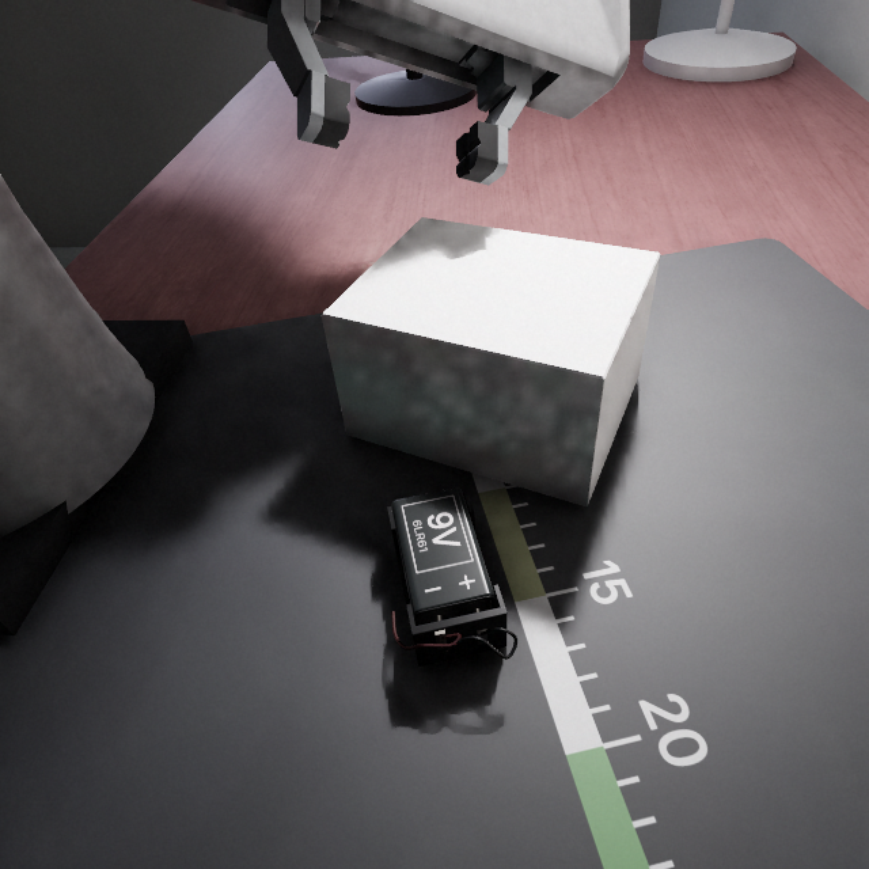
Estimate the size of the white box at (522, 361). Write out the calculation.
Real span ≈ 12.5 cm
Opposite edges: (323, 326), (636, 382)
Span in pixels = √((636 - 323)² + (382 - 326)²) = 318 px
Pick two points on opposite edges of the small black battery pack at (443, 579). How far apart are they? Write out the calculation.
Real span ≈ 5.6 cm
Opposite edges: (426, 493), (459, 657)
Span in pixels = √((459 - 426)² + (657 - 493)²) = 167 px
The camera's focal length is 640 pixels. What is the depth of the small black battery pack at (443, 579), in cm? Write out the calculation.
Distance from the camera = focal length · real span / span in pixels = 640 · 5.6 / 167 = 21.5 cm
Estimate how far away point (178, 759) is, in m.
0.185
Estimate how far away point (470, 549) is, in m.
0.208
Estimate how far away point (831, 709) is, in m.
0.182
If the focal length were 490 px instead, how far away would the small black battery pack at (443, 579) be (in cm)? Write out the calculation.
Distance from the camera = focal length · real span / span in pixels = 490 · 5.6 / 167 = 16.4 cm
